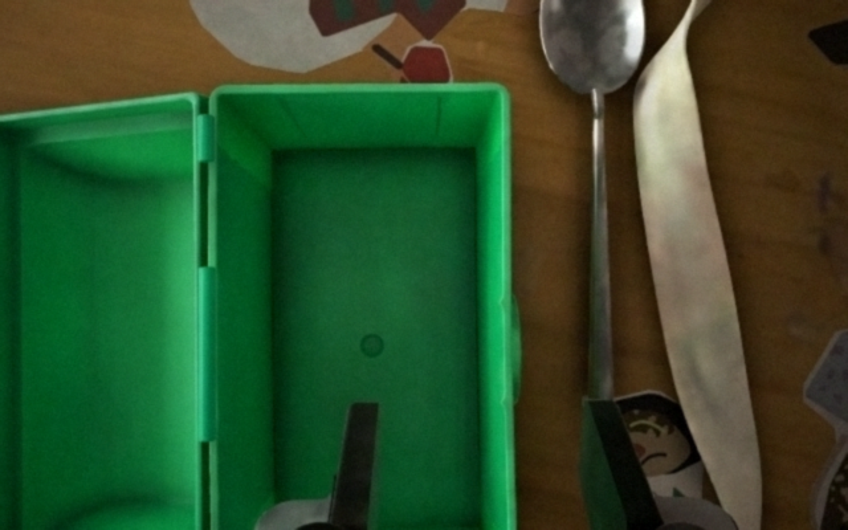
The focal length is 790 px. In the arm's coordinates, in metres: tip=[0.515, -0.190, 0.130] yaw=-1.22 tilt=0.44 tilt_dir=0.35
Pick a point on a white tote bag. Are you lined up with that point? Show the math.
White tote bag: pixel (690, 333)
Spot straight below the gripper: (460, 382)
Offset right in the picture ≈ 0.074 m
Offset up in the picture ≈ 0.017 m
Picture right, in the arm's axes = (cos(yaw), sin(yaw)) = (cos(-1.22), sin(-1.22)) = (0.344, -0.939)
Picture up, in the arm's axes = (-sin(yaw), cos(yaw)) = (0.939, 0.344)
Move = offset right × picture right + offset up × picture up = 0.074 × (0.344, -0.939) + 0.017 × (0.939, 0.344) = (0.041, -0.064) m
New position = tip + move = (0.515, -0.190) + (0.041, -0.064) = (0.556, -0.254) m
Distance to move = √(0.041² + (-0.064)²) = 0.076 m
Lined up (within 0.02 m)? 0.076 ≥ 0.02, so no
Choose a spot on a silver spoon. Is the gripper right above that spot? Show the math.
Silver spoon: pixel (607, 35)
Spot straight below the gripper: (460, 382)
Offset right in the picture ≈ 0.049 m
Offset up in the picture ≈ 0.114 m
Picture right, in the arm's axes = (cos(yaw), sin(yaw)) = (cos(-1.22), sin(-1.22)) = (0.344, -0.939)
Picture up, in the arm's axes = (-sin(yaw), cos(yaw)) = (0.939, 0.344)
Move = offset right × picture right + offset up × picture up = 0.049 × (0.344, -0.939) + 0.114 × (0.939, 0.344) = (0.124, -0.007) m
New position = tip + move = (0.515, -0.190) + (0.124, -0.007) = (0.639, -0.197) m
Distance to move = √(0.124² + (-0.007)²) = 0.124 m
Lined up (within 0.02 m)? 0.124 ≥ 0.02, so no
